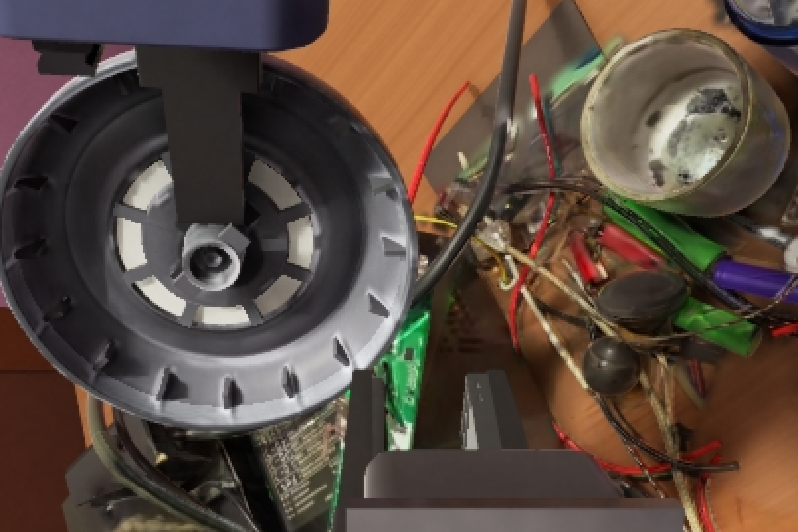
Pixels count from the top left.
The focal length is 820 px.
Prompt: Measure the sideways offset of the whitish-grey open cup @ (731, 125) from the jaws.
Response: right: 17.5 cm

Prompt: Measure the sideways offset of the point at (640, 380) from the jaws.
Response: right: 13.8 cm

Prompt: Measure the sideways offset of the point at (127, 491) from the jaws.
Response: left: 14.7 cm

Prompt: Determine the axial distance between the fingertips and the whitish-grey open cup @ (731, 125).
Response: 27.9 cm

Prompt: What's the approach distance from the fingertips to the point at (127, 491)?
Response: 19.8 cm

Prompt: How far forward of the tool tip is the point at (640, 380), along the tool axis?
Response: 22.4 cm

